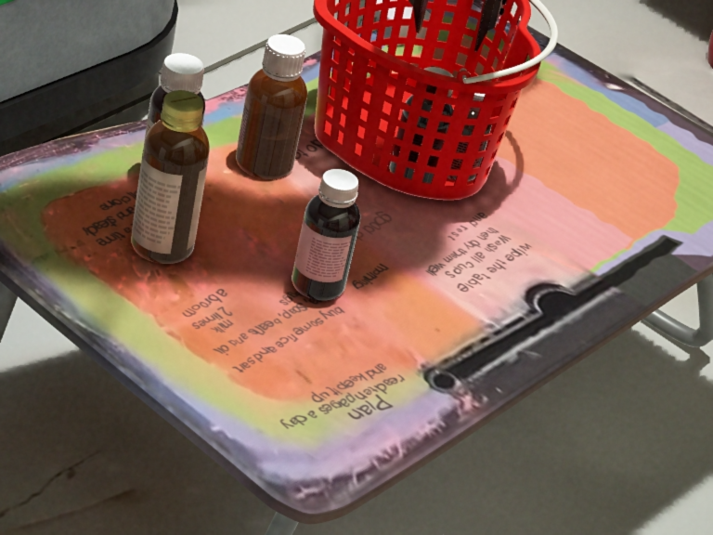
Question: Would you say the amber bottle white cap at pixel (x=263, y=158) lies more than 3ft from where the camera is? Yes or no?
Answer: Yes

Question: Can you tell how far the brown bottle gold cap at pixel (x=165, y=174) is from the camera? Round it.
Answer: 5ft

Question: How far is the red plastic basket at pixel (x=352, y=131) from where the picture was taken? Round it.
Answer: 5ft

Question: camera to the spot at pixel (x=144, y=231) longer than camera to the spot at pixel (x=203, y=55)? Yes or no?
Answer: No

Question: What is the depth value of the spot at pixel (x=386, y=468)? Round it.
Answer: 4ft

